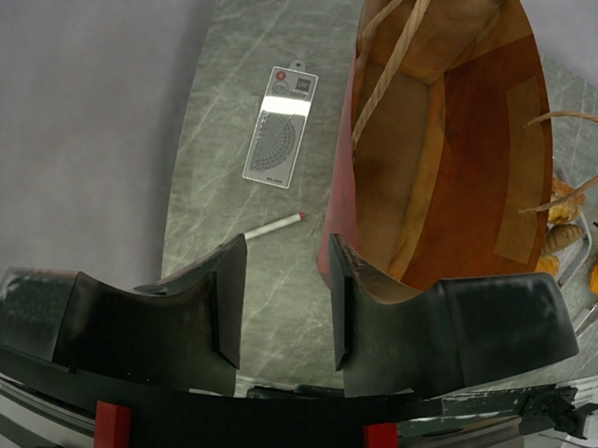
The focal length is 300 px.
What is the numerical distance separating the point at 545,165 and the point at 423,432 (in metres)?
0.56

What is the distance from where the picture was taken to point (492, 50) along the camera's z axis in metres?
0.22

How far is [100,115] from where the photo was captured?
0.28 metres

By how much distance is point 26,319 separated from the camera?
0.03 metres

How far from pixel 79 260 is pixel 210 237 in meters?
0.20

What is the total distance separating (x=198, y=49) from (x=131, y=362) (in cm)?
61.1

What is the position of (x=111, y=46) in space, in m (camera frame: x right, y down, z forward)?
(-0.213, -0.203, 0.257)

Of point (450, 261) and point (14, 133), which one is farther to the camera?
point (450, 261)

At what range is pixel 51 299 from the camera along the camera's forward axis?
3.0cm

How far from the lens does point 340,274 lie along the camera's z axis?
96mm

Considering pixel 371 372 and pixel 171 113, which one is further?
pixel 171 113

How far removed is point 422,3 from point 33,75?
0.924 ft

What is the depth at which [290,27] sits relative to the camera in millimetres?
408

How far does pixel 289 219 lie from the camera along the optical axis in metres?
0.43

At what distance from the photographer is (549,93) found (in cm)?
41.4

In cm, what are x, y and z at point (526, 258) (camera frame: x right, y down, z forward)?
(17.0, 2.6, 18.0)

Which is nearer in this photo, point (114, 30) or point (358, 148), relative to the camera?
point (114, 30)
